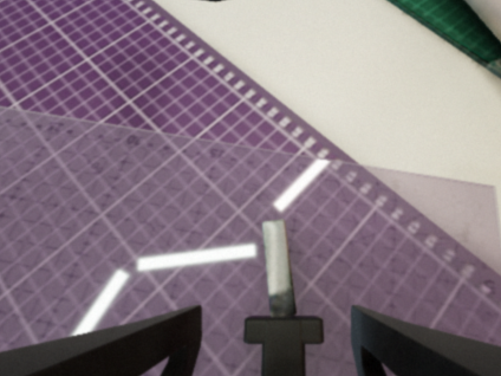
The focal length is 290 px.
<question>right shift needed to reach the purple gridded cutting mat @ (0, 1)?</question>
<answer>No</answer>
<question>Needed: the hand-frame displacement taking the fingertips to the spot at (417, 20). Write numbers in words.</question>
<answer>Ten centimetres right, then sixteen centimetres up, then eleven centimetres forward</answer>
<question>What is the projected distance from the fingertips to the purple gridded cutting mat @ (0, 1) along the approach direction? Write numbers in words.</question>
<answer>Eleven centimetres</answer>
